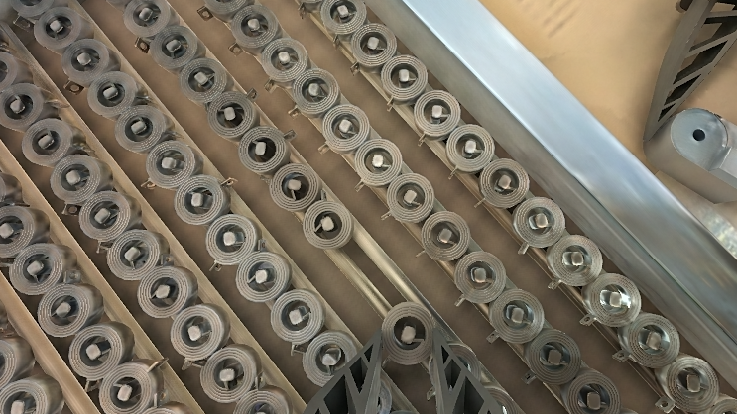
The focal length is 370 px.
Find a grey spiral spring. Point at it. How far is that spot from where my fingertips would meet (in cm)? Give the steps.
Where the fingertips would meet: at (408, 345), depth ≈ 14.3 cm
Grey spiral spring: at (398, 324), depth ≈ 14.4 cm
Forward = object depth − fingertip depth = 14.4 − 14.3 = 0.1 cm
Right of the fingertips ≈ -0.4 cm
Down from the fingertips ≈ -0.7 cm
Distance = √(forward² + right² + down²) = √(0.1² + (-0.4)² + (-0.7)²) = 0.8 cm
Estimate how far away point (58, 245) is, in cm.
16.0
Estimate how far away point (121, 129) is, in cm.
16.4
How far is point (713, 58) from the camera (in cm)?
15.8
